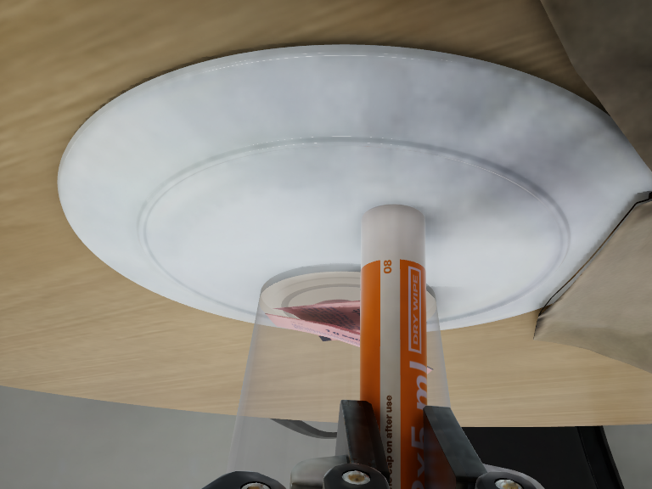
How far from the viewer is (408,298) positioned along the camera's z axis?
0.171 m

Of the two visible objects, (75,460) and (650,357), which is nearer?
(650,357)

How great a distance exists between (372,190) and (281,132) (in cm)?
3.1

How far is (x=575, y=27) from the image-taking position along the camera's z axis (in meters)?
0.130

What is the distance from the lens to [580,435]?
35.62 inches

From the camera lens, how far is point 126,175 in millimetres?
184

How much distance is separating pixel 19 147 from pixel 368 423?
0.400 ft

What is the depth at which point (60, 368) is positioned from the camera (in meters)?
0.403

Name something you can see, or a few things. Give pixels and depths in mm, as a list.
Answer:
- grey-beige napkin (602, 306): 259 mm
- orange marker (401, 403): 159 mm

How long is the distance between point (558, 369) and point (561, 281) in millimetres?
141

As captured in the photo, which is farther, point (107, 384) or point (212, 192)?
point (107, 384)

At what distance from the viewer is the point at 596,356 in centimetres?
33.5

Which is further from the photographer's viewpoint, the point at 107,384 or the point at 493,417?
the point at 493,417

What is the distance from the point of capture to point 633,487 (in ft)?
3.620

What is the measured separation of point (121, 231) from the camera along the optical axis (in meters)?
0.214

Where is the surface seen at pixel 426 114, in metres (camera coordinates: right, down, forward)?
(0.023, -0.030, 0.154)

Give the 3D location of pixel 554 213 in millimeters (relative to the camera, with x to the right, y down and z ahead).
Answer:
(65, -9, 187)
